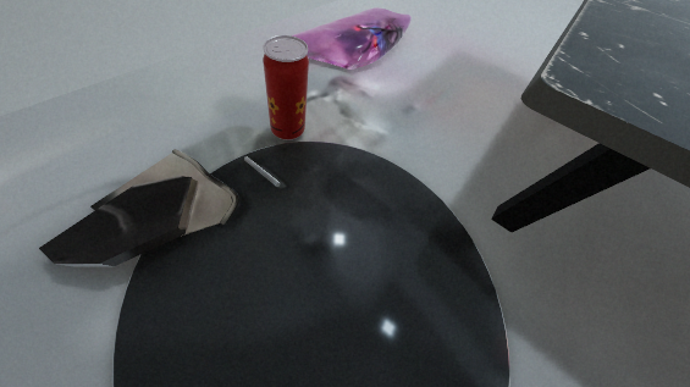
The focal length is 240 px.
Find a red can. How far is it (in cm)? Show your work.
Location: (285, 90)
Opposite edges: (285, 35), (285, 140)
Span in pixels = 140 - 35 = 105 px
Physical span ~ 14.4 cm
Depth = focal length * physical span / span in pixels = 240 * 14.4 / 105 = 32.9 cm
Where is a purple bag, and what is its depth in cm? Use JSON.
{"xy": [334, 43], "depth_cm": 50.3}
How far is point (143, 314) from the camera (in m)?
0.24
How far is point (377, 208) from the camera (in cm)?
29.5
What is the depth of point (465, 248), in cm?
29.9
